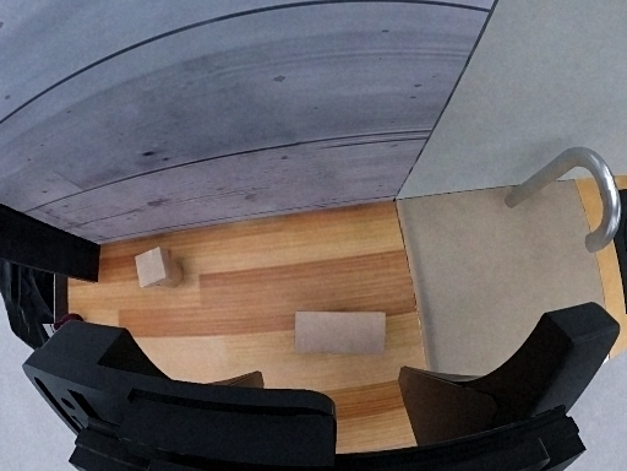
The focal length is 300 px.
Identify whichever of the plain wooden flat block at pixel (343, 334) and the plain wooden cube at pixel (156, 269) lies farther from the camera.
The plain wooden cube

How far back from the lens is the spot at pixel (578, 55)? Answer in centimeters.
8.9 centimeters

What's the distance from my viewpoint to the spot at pixel (543, 285)? Answer in centimeters.
24.7 centimeters

What's the z-distance of the spot at pixel (322, 179) from the camera? Answer in centimeters.
21.4 centimeters

Which of the spot at pixel (418, 84) and the spot at pixel (290, 314) is at the greater distance from the camera?
The spot at pixel (290, 314)

What's the range from the camera to the spot at pixel (474, 420)? Answer in centimeters.
6.6 centimeters

The spot at pixel (371, 336): less than 8.6 centimeters from camera?
Nope

